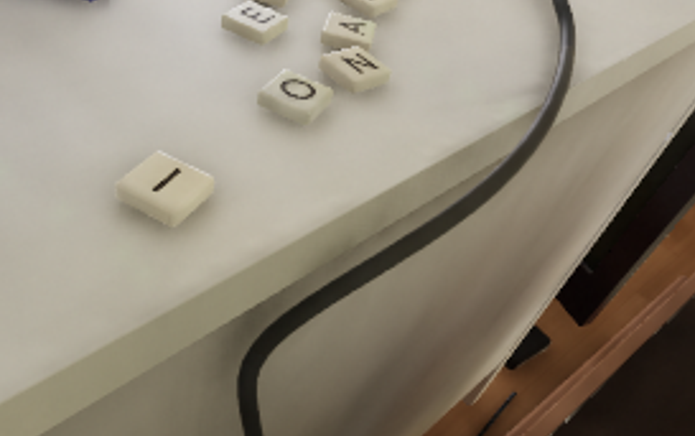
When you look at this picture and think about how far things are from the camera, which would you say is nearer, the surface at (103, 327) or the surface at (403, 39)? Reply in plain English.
The surface at (103, 327) sits closer.
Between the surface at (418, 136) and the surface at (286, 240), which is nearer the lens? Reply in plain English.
The nearer one is the surface at (286, 240).
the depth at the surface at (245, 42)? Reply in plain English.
Approximately 22.6 centimeters.
